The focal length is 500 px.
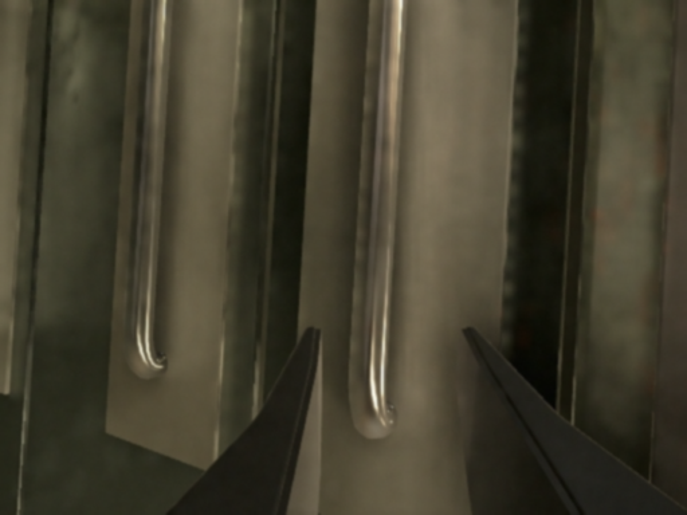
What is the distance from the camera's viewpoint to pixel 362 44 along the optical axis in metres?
0.132

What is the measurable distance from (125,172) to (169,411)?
8.7 centimetres

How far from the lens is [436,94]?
0.121 m

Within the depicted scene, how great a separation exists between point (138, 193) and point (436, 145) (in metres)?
0.095

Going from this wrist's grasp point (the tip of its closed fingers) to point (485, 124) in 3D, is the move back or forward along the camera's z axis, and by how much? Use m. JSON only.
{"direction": "forward", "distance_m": 0.018}

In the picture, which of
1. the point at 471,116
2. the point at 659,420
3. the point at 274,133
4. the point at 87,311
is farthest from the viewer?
the point at 87,311

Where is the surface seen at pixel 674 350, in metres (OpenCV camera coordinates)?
(0.056, 0.016, 0.084)

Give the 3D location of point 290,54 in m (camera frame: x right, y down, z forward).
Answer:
(-0.016, -0.060, 0.147)

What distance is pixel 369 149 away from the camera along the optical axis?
0.114m

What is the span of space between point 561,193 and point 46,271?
0.204 m

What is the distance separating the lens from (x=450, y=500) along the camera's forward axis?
115mm

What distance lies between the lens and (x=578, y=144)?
10.8cm

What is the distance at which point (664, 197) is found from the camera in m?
0.086

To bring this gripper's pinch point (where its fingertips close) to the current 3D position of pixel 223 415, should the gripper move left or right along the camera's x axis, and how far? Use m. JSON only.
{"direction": "left", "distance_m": 0.047}

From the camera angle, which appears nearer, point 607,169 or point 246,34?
point 607,169

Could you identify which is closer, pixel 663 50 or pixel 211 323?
pixel 663 50

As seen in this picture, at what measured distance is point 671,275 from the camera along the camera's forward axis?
0.277ft

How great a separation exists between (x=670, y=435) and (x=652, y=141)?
0.051m

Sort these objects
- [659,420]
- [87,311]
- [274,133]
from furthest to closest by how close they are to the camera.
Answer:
[87,311]
[274,133]
[659,420]

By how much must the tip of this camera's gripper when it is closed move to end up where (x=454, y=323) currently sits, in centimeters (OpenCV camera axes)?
(1.7, -0.3, 2.0)

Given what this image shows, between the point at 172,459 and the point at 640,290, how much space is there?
0.149 metres

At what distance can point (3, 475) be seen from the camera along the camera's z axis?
0.739ft

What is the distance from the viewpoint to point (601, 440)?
0.091 m

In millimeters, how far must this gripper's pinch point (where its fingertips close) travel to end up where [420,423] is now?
33

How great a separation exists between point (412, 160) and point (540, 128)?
0.098ft

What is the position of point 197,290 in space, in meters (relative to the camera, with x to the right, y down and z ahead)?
(-0.047, 0.011, 0.161)
